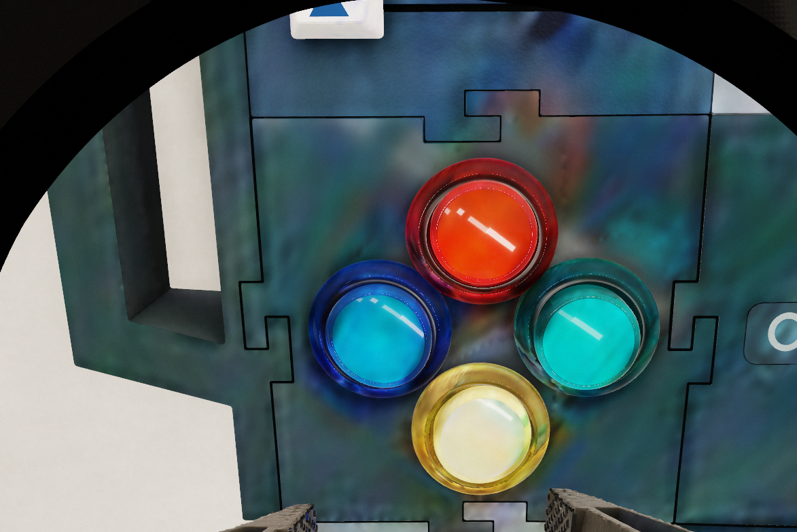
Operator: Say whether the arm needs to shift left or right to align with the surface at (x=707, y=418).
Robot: Right, as far as I can tell.
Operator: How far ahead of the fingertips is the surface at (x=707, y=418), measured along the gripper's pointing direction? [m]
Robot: The surface at (x=707, y=418): 0.039 meters.
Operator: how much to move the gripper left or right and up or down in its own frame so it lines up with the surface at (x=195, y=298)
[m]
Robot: It's 0.064 meters to the left and 0.027 meters up.
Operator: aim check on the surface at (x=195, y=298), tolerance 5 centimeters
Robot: Nope
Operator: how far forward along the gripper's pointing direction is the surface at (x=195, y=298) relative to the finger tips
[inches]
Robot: Approx. 2.7 inches.
